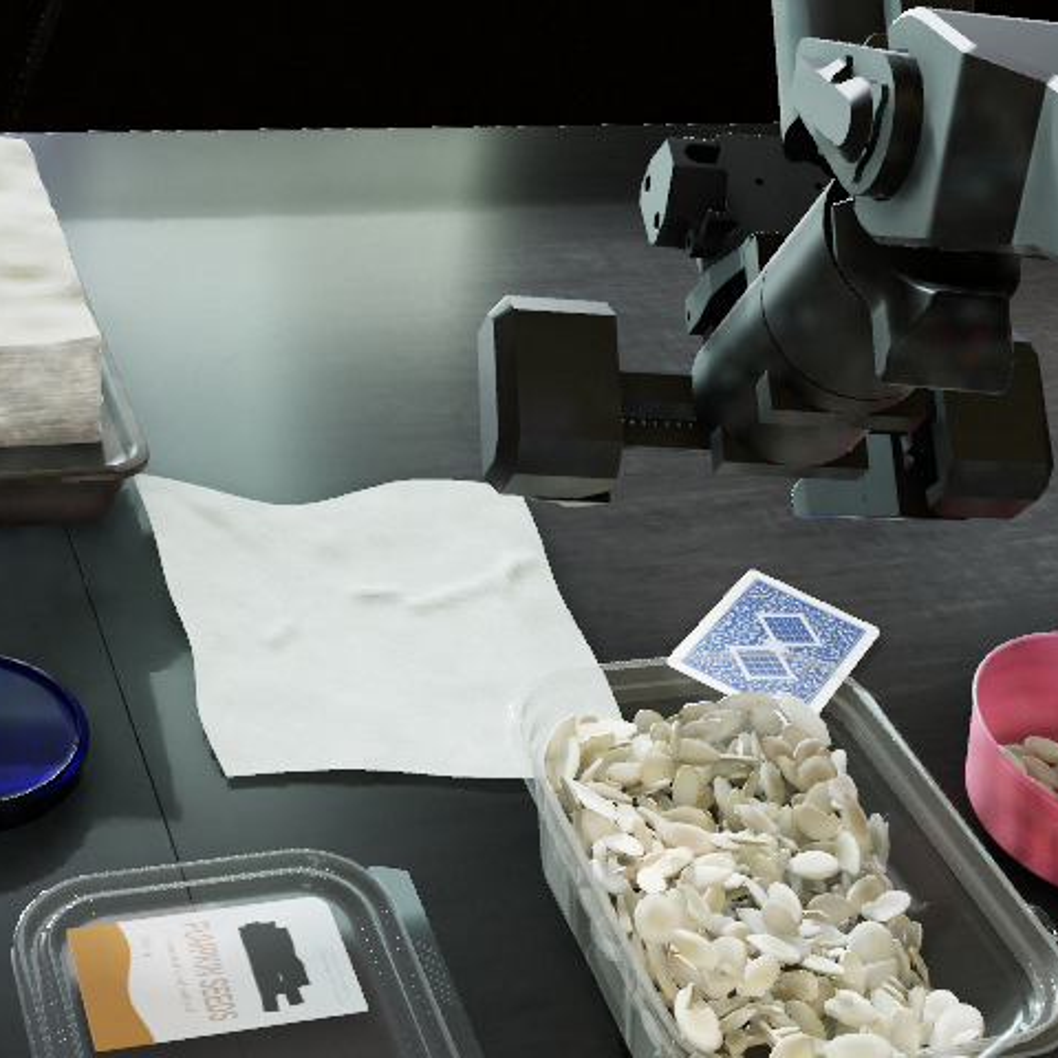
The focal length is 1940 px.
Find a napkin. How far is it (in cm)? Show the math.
Location: (318, 627)
Opposite edges: (183, 624), (579, 628)
Span in pixels = sqrt((579 - 183)^2 + (628 - 624)^2) = 396 px
Actual span ≈ 16.5 cm
Distance from the camera = focal length * actual span / span in pixels = 1940 * 16.5 / 396 = 80.8 cm
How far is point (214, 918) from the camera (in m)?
0.650
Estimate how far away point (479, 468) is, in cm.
90.1
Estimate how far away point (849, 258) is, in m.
0.513
